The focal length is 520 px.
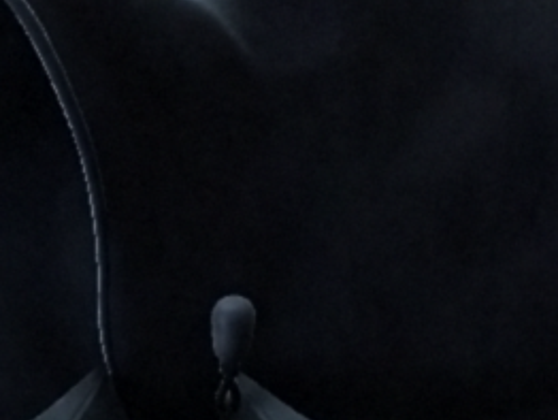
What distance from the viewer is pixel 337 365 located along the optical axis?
5.02 inches

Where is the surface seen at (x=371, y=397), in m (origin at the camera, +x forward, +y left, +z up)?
(0.132, -0.020, -0.044)

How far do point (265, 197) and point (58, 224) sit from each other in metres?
0.062

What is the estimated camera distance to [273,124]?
121 mm

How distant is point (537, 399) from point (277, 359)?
71 mm

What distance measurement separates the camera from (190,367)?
0.379ft

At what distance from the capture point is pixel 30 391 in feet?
0.419

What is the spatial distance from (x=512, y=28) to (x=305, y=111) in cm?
6.9

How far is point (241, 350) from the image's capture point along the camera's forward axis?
92 millimetres

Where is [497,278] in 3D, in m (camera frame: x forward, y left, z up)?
(0.147, -0.051, -0.017)

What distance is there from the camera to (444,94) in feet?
0.491

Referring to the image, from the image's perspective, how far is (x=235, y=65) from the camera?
0.375ft

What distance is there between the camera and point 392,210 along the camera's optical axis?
0.438ft

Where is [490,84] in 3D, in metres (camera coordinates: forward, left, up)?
(0.155, -0.052, 0.033)

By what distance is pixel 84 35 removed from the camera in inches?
3.65
